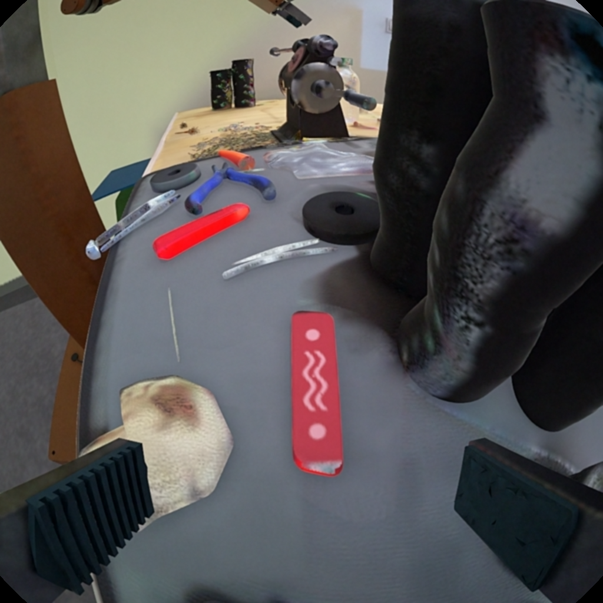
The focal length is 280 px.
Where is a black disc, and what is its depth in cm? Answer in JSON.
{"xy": [348, 208], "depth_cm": 21.1}
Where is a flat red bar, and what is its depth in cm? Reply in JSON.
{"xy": [322, 402], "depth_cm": 10.9}
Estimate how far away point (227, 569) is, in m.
0.072
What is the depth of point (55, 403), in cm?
51.7
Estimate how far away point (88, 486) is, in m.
0.038
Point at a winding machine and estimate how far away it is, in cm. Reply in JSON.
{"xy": [320, 117], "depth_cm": 36.6}
